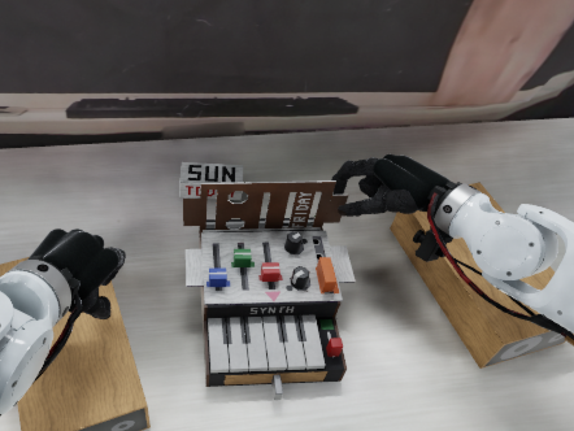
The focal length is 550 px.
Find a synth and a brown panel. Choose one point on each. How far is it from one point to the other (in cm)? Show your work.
Synth: pixel (251, 343), depth ≈ 75.6 cm
Brown panel: pixel (329, 203), depth ≈ 81.9 cm
Offset in the image plane ≈ 22.8 cm
Depth offset = 81.9 - 75.6 = 6.3 cm
Straight-line distance = √(offset in the image plane² + depth offset²) = √(22.8² + 6.3²) = 23.7 cm
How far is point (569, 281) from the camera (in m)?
0.59
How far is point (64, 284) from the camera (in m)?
0.52
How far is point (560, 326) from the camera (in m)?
0.62
